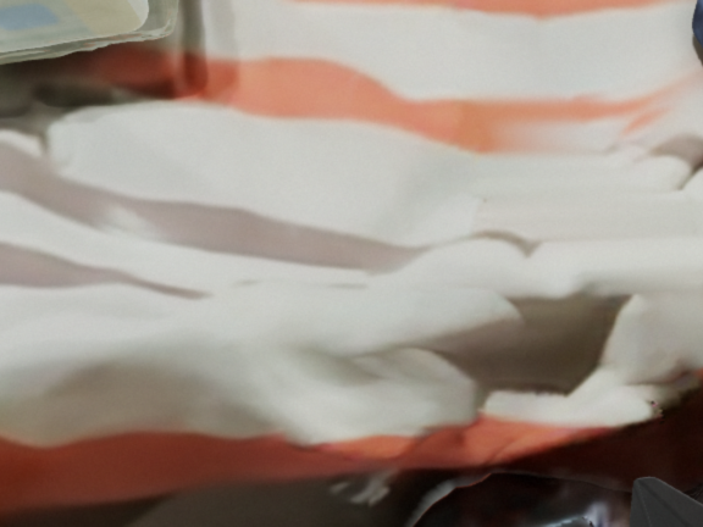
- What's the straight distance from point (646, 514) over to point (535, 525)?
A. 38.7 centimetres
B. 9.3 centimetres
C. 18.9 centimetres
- C
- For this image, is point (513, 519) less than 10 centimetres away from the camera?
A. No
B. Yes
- A
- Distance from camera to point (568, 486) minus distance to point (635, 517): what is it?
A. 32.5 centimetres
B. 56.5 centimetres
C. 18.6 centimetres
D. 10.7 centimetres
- C
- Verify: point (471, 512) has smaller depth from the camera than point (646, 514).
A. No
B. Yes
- A
